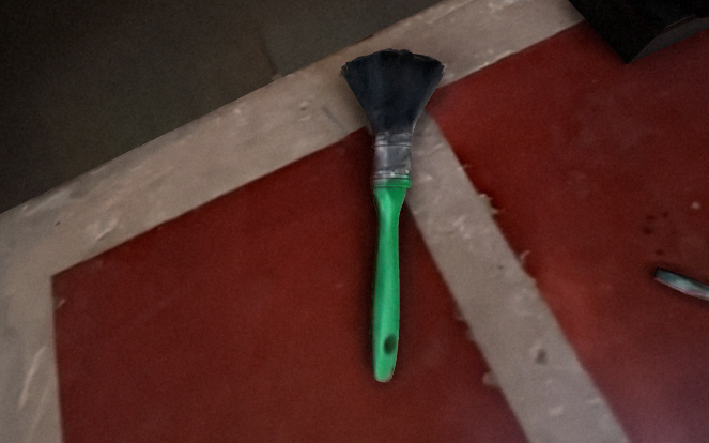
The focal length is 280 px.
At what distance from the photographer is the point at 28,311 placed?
194 mm

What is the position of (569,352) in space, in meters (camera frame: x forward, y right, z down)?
(0.139, 0.107, 0.064)

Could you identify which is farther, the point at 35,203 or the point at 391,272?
the point at 35,203

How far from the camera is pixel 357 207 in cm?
17.1

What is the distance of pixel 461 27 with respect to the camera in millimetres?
185

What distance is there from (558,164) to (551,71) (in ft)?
0.206

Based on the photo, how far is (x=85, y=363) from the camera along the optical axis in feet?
0.587

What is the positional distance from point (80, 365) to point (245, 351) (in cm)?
11.1

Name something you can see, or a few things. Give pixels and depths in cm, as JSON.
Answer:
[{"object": "green handled brush", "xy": [392, 107], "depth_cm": 15.5}]

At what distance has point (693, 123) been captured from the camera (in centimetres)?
15.0

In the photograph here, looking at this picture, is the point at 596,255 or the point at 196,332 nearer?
the point at 596,255

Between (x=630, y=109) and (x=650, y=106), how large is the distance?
11 mm

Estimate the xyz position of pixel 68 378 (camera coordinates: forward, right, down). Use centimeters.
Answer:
(17.9, -17.9, 9.8)

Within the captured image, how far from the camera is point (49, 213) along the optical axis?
20.9 cm

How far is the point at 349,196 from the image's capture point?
173 mm

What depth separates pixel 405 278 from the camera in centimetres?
15.8

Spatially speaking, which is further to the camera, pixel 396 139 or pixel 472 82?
pixel 472 82

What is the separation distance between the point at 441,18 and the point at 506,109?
84 mm
